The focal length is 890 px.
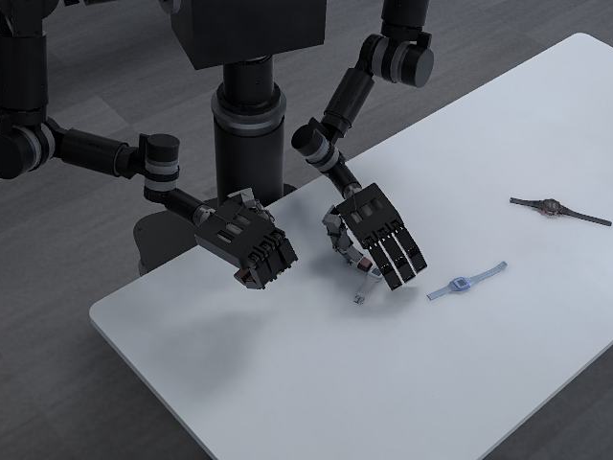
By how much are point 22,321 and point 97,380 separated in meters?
0.357

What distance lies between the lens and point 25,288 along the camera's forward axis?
2962 mm

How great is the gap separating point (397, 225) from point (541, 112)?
81.3 centimetres

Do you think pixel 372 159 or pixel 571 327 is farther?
pixel 372 159

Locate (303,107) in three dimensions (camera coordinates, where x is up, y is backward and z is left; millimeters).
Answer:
(513, -3721, 14)

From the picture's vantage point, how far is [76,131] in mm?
1889

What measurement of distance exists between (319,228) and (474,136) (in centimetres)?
56.3

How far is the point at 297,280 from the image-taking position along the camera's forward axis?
200.5 cm

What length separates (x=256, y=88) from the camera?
198.5 centimetres

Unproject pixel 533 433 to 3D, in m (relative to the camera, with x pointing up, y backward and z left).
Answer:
(-0.604, -2.625, -0.676)

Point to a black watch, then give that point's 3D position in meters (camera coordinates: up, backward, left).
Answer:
(557, 208), at (0.053, -2.184, -0.621)

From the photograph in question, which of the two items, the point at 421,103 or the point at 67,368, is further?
the point at 421,103

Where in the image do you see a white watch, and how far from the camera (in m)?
[374,271], 2.016 m

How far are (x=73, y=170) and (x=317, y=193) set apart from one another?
1499 millimetres

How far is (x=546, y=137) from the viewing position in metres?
2.405

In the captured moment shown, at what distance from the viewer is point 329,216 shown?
1.989 metres

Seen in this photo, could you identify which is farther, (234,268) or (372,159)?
(372,159)

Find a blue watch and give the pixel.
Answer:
(461, 285)

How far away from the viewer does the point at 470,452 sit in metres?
1.703

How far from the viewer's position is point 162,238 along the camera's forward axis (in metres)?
2.598
